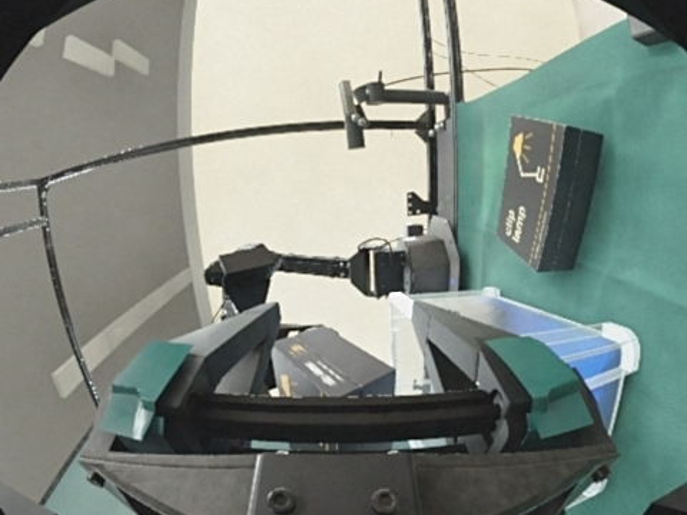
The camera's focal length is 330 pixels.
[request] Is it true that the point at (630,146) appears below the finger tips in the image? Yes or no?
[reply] No.
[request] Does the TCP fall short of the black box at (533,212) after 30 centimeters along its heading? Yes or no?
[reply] No.
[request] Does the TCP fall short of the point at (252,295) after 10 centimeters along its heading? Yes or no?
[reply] Yes.
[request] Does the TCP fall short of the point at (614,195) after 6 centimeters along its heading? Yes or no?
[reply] Yes.
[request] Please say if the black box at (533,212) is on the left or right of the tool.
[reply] Right.
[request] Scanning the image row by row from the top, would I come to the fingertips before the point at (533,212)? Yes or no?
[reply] No.
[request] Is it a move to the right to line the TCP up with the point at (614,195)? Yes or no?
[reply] Yes.
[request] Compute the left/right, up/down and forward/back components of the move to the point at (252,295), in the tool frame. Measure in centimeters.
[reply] 11.0 centimeters left, 9.9 centimeters down and 16.8 centimeters forward.
